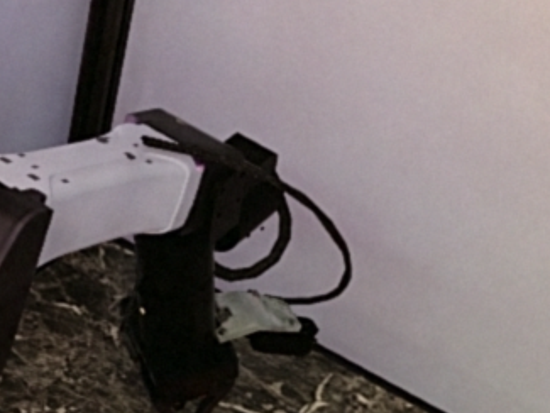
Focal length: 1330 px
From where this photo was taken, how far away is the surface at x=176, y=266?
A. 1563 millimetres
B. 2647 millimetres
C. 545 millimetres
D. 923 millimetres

D.

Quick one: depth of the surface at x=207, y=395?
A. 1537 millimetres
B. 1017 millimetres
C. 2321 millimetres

B.

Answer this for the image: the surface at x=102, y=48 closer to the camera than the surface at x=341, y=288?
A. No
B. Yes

A.

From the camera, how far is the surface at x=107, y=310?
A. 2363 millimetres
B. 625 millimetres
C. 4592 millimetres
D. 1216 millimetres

D.

